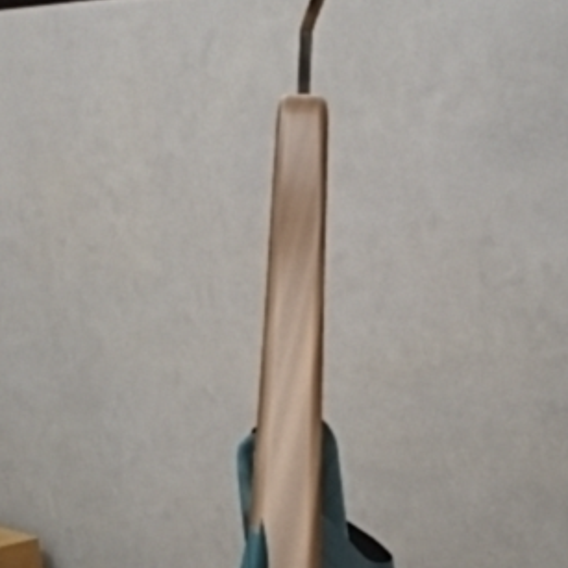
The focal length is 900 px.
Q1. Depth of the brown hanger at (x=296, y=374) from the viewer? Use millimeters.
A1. 172 mm

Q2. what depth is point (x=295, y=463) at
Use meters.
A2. 0.156 m

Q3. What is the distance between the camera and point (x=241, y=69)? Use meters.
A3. 1.396 m

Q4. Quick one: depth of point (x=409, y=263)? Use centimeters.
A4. 124.1 cm

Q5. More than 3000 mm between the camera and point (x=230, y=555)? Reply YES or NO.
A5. NO

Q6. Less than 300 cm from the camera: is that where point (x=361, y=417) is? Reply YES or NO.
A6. YES

